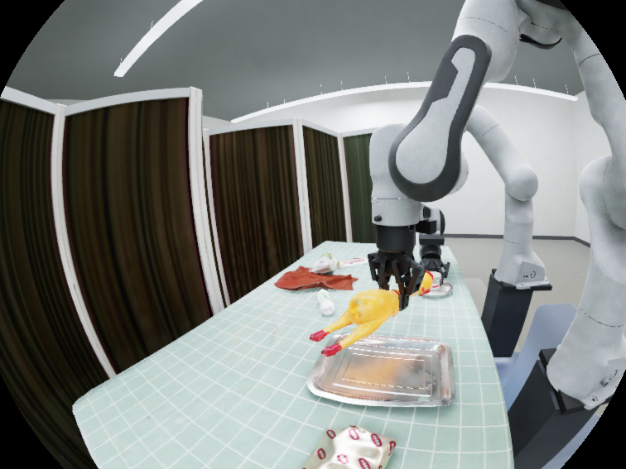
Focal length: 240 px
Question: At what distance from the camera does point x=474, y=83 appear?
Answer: about 8 inches

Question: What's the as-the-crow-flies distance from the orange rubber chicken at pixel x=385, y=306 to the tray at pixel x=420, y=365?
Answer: about 6 inches

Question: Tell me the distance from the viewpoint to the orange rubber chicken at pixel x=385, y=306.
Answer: about 15 inches

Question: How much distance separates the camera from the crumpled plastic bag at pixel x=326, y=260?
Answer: about 35 inches

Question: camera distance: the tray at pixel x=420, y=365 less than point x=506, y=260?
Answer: yep

